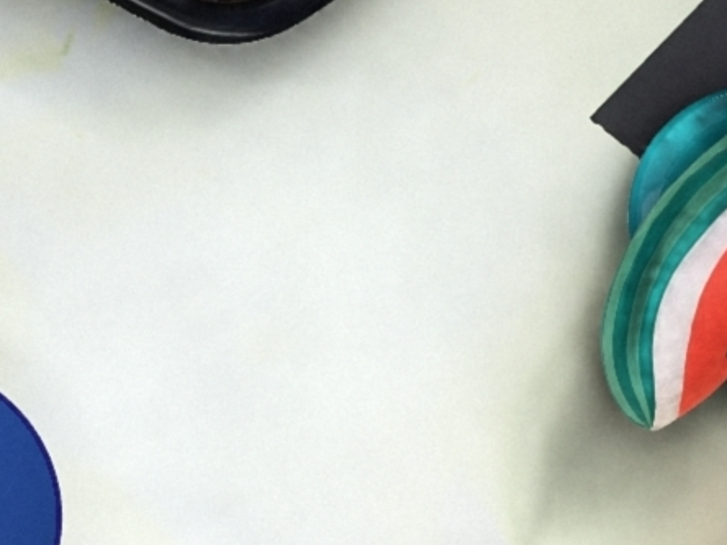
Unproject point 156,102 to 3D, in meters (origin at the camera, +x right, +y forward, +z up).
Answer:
(-0.060, 0.590, 0.050)

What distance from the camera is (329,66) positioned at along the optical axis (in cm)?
60.4

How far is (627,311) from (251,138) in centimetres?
12.4

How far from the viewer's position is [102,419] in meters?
0.548

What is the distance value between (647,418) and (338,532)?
0.088 meters

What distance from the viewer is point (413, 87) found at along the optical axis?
1.984ft

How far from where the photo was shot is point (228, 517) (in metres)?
0.542

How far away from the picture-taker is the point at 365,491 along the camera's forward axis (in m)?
0.550

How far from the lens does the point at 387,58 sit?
0.608 meters

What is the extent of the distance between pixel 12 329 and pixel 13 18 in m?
0.099

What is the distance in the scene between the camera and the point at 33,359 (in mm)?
552

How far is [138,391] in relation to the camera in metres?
0.553

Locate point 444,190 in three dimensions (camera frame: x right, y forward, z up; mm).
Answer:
(23, 592, 24)

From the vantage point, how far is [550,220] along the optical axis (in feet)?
1.946

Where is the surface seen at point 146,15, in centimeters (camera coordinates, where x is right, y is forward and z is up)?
(-6.1, 57.2, 7.2)
